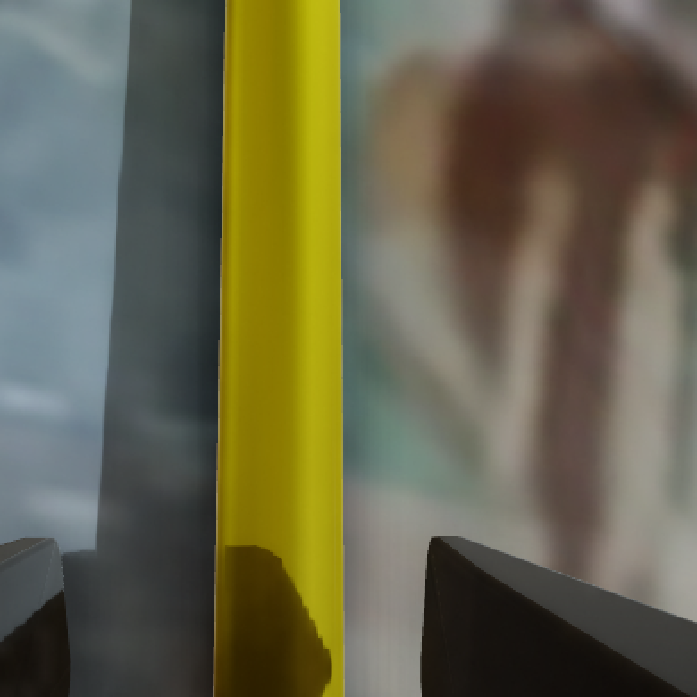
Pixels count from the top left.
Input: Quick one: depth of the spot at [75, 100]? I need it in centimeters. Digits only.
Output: 10.5
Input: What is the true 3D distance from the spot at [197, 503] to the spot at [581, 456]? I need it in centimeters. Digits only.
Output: 4.3
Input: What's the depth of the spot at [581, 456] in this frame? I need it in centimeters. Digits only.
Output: 10.1
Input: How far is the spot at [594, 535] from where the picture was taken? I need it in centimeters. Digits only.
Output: 9.9
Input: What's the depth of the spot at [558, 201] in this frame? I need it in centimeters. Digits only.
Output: 10.6
